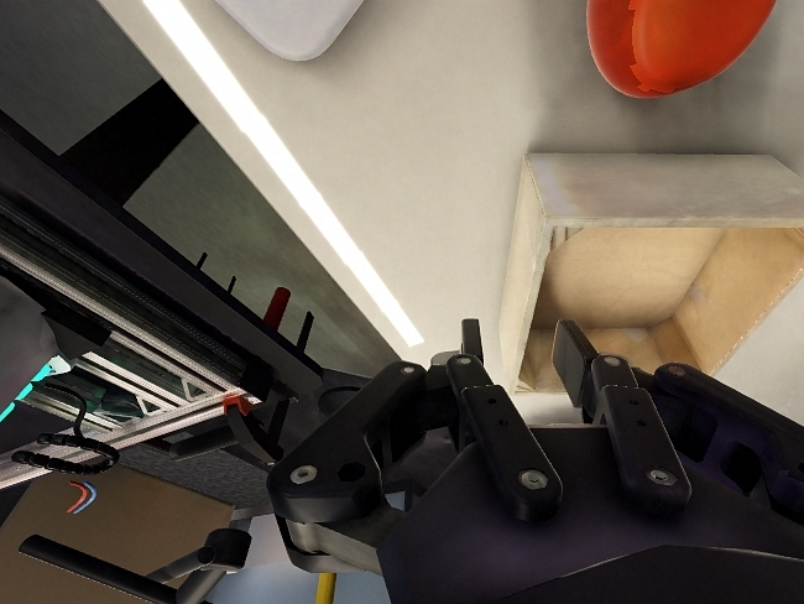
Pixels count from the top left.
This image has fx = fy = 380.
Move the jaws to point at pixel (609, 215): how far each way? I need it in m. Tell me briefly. About 0.038 metres right and 0.051 metres up.
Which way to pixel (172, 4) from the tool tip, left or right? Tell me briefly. Going by the photo, left.
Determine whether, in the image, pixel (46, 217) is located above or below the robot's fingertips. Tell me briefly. Pixel (46, 217) appears above the robot's fingertips in the image.
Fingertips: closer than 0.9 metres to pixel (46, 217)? yes
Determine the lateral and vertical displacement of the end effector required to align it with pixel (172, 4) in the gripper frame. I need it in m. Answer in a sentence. Shift 0.137 metres left and 0.126 metres up.
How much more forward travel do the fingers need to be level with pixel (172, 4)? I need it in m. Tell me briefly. Close to 0.044 metres.
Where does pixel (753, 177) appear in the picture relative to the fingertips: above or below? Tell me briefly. Pixel (753, 177) appears above the fingertips in the picture.
